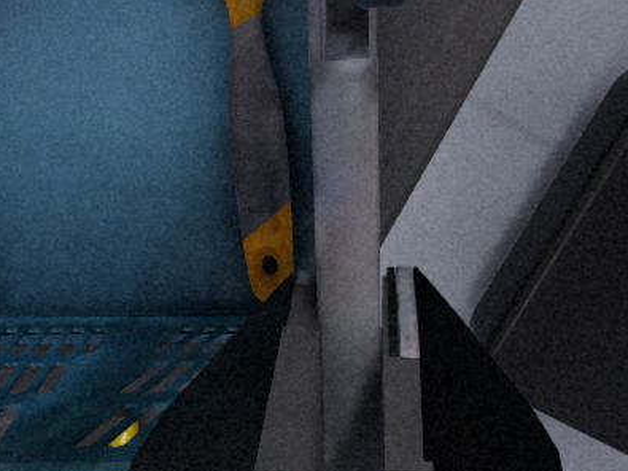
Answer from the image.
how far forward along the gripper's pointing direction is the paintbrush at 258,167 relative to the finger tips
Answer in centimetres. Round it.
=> 11
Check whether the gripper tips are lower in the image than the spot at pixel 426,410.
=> no
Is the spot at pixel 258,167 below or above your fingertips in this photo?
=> above
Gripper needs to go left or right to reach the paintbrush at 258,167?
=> left
